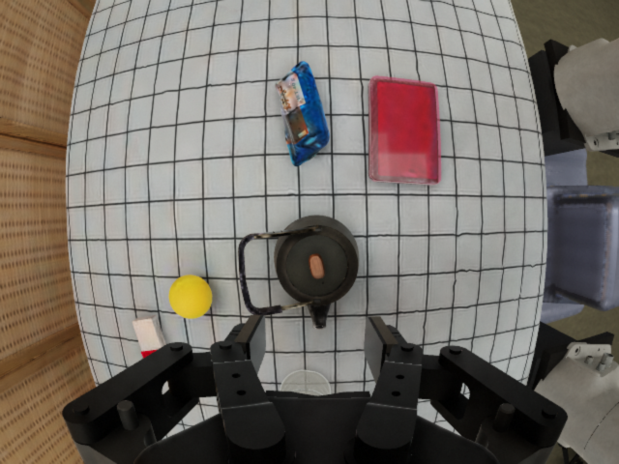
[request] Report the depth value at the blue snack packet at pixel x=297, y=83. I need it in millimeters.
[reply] Maybe 290 mm.
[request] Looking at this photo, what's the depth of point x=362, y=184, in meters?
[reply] Estimated at 0.334 m.
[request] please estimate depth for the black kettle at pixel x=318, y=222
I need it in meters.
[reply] It's roughly 0.292 m from the lens.
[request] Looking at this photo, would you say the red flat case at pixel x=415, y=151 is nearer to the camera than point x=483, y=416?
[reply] No.
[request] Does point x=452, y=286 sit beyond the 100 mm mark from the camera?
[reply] Yes.
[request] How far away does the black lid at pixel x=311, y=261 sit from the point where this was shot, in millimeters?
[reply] Around 278 mm.
